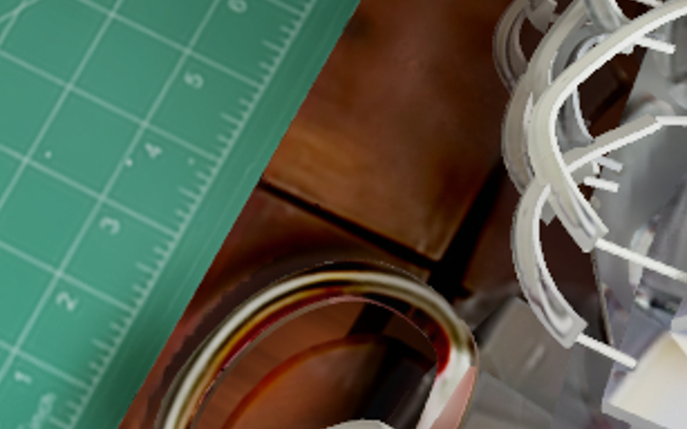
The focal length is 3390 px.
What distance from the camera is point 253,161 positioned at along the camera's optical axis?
979 millimetres

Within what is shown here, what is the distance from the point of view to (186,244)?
97.3 cm

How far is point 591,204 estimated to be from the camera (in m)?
0.920

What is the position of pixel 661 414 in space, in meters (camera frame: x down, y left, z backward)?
(0.053, -0.083, -0.888)

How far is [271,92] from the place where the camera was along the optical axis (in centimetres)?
98.5

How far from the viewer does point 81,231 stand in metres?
0.976

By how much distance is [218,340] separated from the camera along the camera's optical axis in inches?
37.79

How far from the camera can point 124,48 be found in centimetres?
99.2

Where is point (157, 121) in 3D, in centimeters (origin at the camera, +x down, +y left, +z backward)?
(-2.7, 5.4, -98.4)

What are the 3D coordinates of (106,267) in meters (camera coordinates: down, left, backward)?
(0.015, 0.068, -0.972)

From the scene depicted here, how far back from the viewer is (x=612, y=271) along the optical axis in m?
0.914

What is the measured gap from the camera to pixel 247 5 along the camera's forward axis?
0.993 metres

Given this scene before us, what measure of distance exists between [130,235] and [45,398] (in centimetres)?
5.3

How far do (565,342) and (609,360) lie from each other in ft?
0.185
